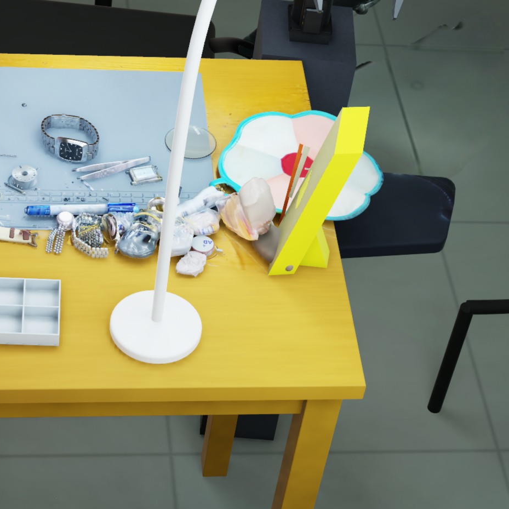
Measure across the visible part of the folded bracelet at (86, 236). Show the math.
Actual size ~ 3.1 cm
Edges: (77, 236), (103, 236)
Apparent size = 103 - 77 = 26 px
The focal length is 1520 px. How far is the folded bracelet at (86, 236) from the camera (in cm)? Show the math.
Distance from the camera = focal length * actual size / apparent size = 1520 * 3.1 / 26 = 181.2 cm
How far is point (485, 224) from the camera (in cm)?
337.4
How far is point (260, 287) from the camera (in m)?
1.895
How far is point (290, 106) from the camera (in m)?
2.151
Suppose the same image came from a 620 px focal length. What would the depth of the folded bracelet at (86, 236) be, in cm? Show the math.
Distance from the camera = focal length * actual size / apparent size = 620 * 3.1 / 26 = 73.9 cm
